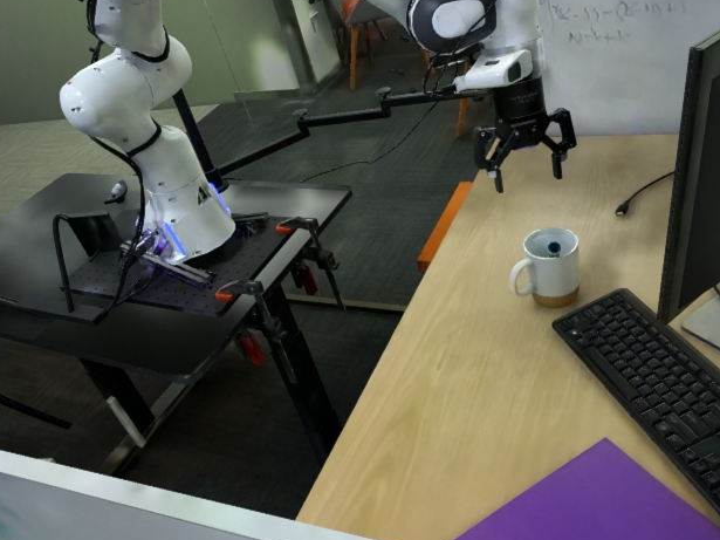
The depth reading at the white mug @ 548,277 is 105.5 cm.
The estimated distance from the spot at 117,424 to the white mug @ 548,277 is 177.9 cm.
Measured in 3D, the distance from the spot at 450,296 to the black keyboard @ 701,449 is 49.6 cm.
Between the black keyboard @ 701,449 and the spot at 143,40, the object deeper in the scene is the spot at 143,40.
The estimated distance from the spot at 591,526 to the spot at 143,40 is 94.4 cm.
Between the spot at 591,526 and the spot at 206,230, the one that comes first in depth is the spot at 591,526.
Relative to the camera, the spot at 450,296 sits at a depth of 119.3 cm.
